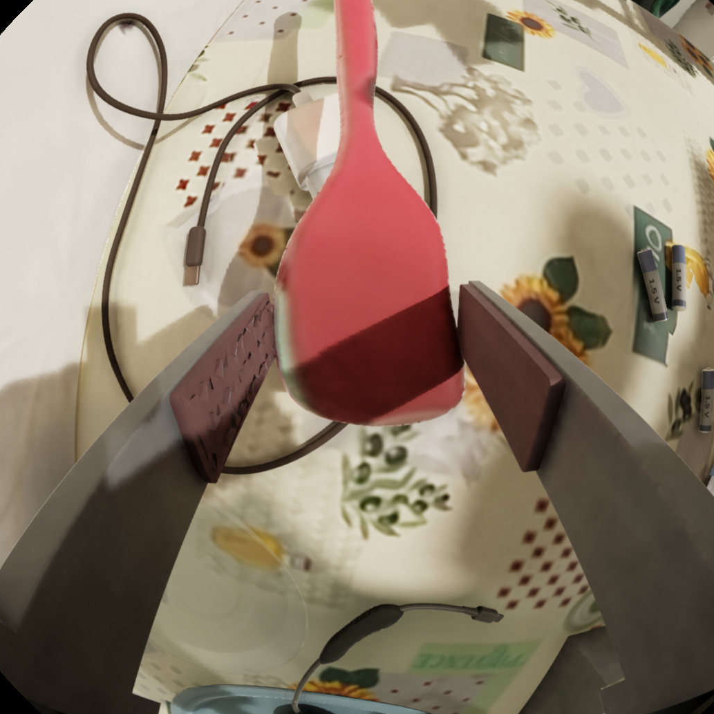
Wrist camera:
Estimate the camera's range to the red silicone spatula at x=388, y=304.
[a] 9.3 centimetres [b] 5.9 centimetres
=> [a]
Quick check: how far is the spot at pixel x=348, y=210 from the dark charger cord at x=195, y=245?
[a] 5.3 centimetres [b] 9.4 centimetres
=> [b]
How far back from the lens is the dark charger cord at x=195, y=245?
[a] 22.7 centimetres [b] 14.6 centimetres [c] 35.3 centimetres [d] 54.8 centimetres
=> [b]
